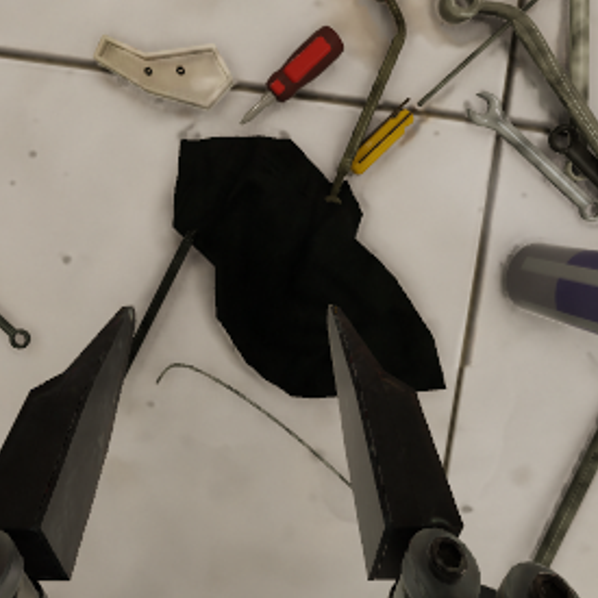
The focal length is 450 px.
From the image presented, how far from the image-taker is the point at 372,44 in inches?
10.47

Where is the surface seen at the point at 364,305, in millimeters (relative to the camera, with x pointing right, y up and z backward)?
(35, 4, -288)

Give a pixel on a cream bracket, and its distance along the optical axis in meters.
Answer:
(196,83), 0.250 meters

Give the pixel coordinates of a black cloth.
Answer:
[244,185]

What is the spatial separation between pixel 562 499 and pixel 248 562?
0.213 m

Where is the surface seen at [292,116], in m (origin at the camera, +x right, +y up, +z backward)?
(-0.008, 0.121, -0.269)

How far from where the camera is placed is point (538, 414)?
0.332 m

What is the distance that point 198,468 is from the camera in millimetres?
312

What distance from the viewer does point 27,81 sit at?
0.801ft

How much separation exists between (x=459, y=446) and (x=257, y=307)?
16.5cm

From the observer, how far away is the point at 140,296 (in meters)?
0.282

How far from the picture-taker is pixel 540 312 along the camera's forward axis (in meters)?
0.290

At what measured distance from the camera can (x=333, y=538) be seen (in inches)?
13.13

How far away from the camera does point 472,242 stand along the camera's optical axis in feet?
0.989

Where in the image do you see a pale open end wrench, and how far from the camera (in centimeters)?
(581,53), 27.8 centimeters

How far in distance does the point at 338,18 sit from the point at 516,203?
6.43 inches

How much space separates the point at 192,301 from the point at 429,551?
23.5cm
